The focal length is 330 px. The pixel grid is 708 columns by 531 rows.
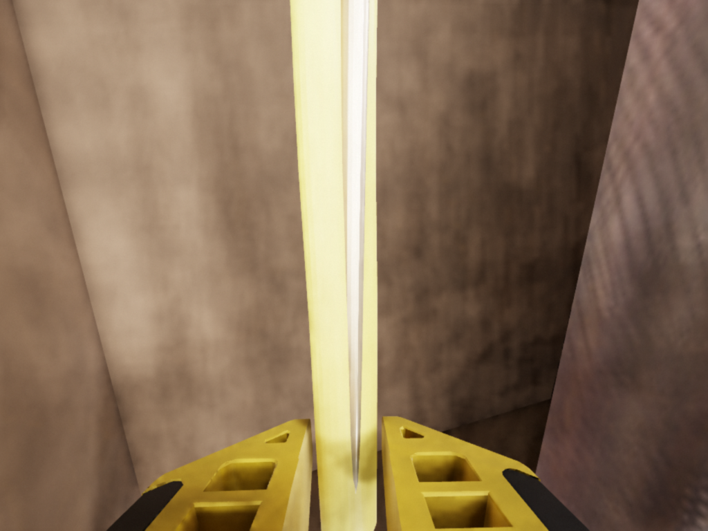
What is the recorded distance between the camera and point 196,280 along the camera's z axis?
195 millimetres

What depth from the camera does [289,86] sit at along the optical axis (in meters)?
0.182

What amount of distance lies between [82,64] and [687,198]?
22.8cm

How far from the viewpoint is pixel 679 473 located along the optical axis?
8.1 cm

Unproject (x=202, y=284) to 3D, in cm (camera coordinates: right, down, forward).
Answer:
(-9.1, 1.1, 19.7)

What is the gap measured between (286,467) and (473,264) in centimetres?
23.1

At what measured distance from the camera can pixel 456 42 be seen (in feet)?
0.676

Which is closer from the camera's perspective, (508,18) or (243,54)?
(243,54)

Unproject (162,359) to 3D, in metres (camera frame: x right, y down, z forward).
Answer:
(-0.118, 0.058, 0.202)

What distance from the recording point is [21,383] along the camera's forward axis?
0.120 metres

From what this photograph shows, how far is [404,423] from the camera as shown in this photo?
8.1cm

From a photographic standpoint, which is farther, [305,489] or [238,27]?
[238,27]

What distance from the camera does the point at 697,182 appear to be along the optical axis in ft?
0.235

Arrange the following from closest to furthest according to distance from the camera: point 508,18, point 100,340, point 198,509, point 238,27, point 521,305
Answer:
point 198,509 < point 238,27 < point 100,340 < point 508,18 < point 521,305

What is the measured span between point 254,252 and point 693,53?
0.628 feet

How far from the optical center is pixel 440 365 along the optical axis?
0.927 feet

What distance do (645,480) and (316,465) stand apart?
236 mm
